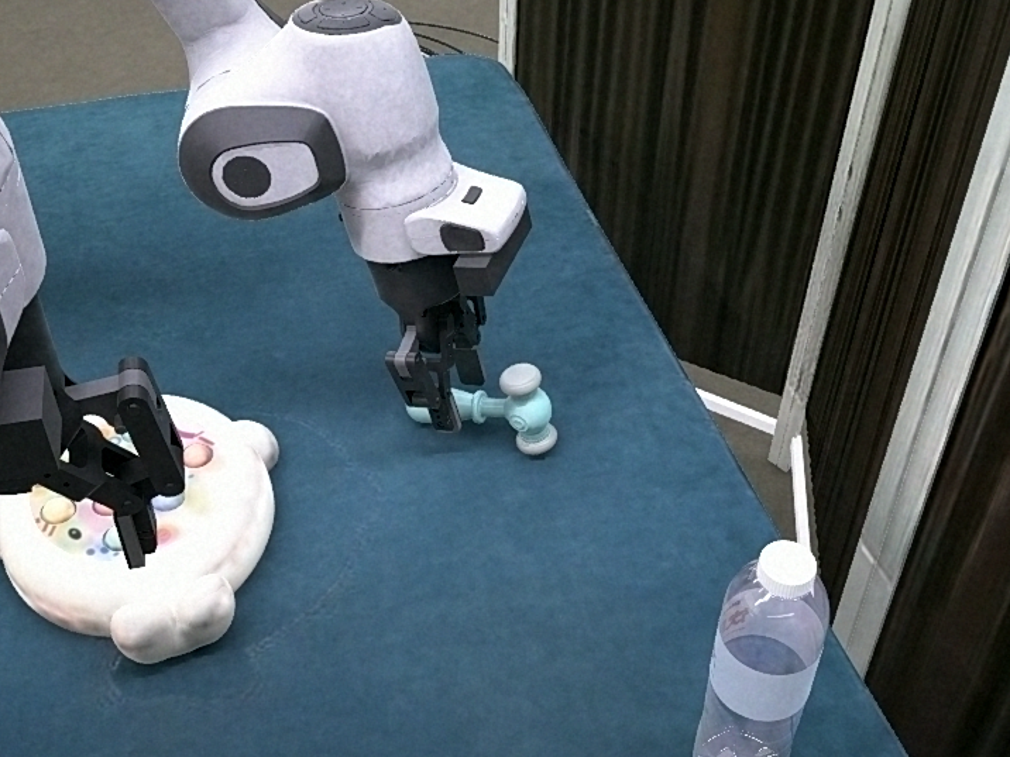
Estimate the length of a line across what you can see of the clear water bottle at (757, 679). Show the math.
Real size ≈ 5.9 cm
Opposite edges: (709, 667), (809, 692)
Apparent size = √((809 - 709)² + (692 - 667)²) = 103 px
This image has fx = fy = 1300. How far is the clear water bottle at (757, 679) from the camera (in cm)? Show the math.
Distance from the camera = focal length × real size / apparent size = 1300 × 5.9 / 103 = 74.5 cm
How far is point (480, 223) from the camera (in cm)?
90.0
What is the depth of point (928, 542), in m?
1.338
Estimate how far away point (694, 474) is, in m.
1.047
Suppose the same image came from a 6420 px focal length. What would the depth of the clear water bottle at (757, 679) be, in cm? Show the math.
Distance from the camera = focal length × real size / apparent size = 6420 × 5.9 / 103 = 367.7 cm
